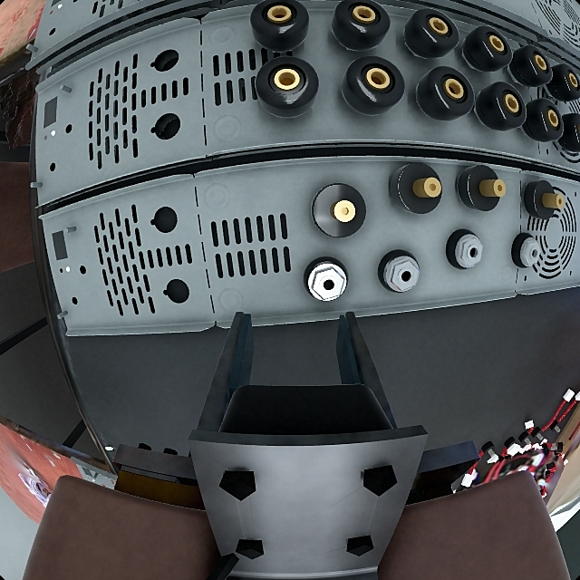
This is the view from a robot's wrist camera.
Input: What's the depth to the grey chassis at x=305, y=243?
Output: 17.6 centimetres
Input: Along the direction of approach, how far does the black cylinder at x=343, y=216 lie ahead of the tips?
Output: 3.9 centimetres
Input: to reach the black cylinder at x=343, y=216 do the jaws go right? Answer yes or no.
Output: yes
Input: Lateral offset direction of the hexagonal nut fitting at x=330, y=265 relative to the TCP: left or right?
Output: right
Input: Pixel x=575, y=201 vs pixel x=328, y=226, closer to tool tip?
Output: pixel x=328, y=226
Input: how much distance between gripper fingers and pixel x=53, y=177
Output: 20.8 centimetres
